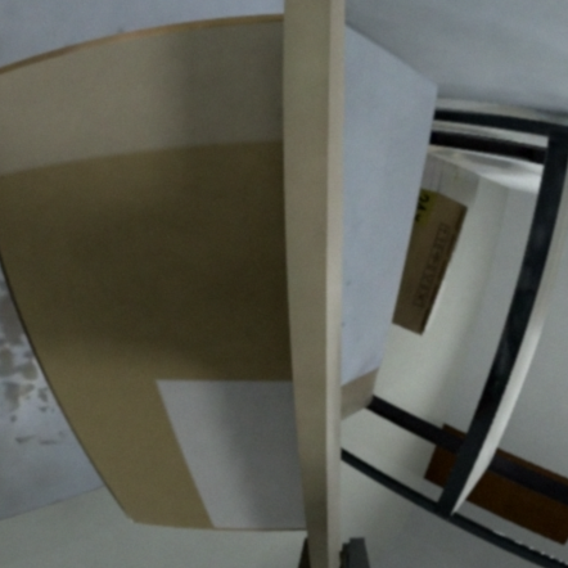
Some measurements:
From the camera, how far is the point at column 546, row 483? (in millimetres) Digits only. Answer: 888
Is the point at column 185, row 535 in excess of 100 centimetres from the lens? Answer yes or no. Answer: yes
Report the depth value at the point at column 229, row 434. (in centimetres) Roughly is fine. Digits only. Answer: 21
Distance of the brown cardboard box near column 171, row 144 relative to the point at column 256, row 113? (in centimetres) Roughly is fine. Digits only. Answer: 3
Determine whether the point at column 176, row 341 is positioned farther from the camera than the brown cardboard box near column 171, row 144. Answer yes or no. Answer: yes
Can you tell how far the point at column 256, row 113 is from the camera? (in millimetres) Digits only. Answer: 130
